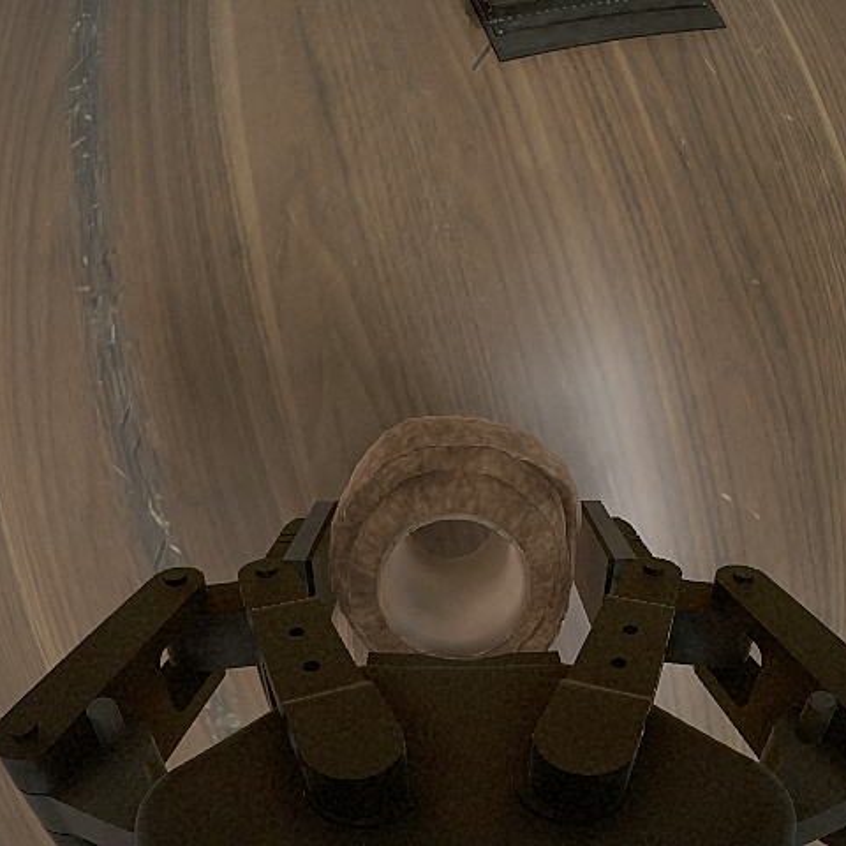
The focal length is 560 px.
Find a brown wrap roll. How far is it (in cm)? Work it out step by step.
Location: (420, 471)
Endpoints: (329, 543), (579, 532)
Size in pixels = sqrt((579 - 329)**2 + (543 - 532)**2) = 250 px
Real size ~ 5.7 cm
Depth = focal length * real size / size in pixels = 560 * 5.7 / 250 = 12.8 cm
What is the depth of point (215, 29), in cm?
20.9
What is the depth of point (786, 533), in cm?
22.1
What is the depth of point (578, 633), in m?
0.221
